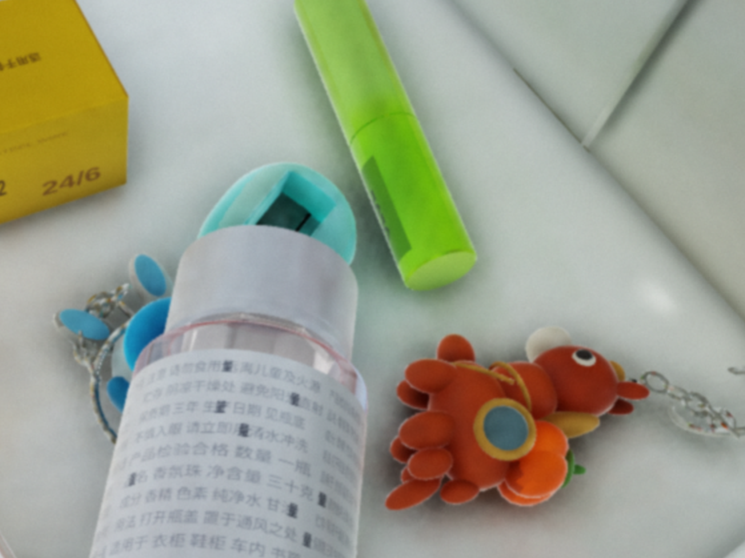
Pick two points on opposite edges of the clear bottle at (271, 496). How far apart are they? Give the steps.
Physical size ≈ 3.7 cm
Edge pixels: (112, 461), (358, 516)
Apparent size = sqrt((358 - 112)^2 + (516 - 461)^2) = 252 px
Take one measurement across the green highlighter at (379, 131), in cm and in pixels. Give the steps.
Physical size ≈ 1.6 cm
Edge pixels: (348, 145), (415, 116)
Apparent size = sqrt((415 - 348)^2 + (145 - 116)^2) = 73 px
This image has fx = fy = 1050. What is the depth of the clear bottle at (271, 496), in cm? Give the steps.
Depth = focal length * physical size / apparent size = 1050 * 3.7 / 252 = 15.4 cm
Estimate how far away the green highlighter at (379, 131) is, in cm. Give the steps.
Depth = focal length * physical size / apparent size = 1050 * 1.6 / 73 = 23.0 cm
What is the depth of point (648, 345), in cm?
23.8
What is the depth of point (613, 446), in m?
0.225
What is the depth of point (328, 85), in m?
0.238
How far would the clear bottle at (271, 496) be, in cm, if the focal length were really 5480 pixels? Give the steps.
Depth = focal length * physical size / apparent size = 5480 * 3.7 / 252 = 80.5 cm
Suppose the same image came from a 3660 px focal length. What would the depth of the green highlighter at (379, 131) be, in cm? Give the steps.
Depth = focal length * physical size / apparent size = 3660 * 1.6 / 73 = 80.2 cm
